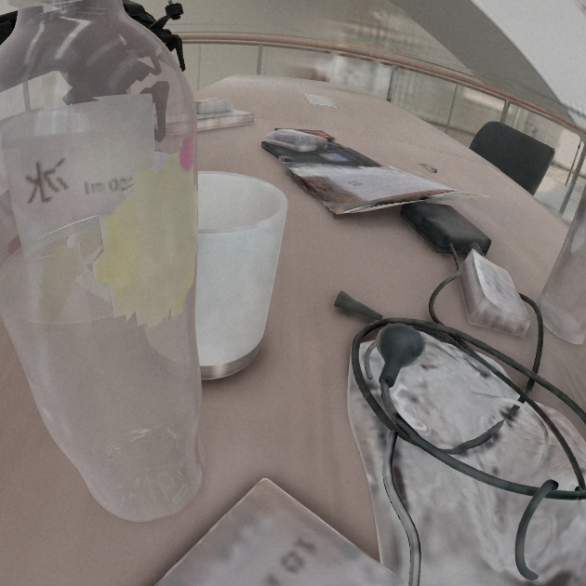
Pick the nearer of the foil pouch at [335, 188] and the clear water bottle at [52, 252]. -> The clear water bottle.
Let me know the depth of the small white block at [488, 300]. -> 321 mm.
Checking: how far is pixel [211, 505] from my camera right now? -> 171 mm.
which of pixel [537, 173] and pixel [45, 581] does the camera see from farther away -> Pixel [537, 173].
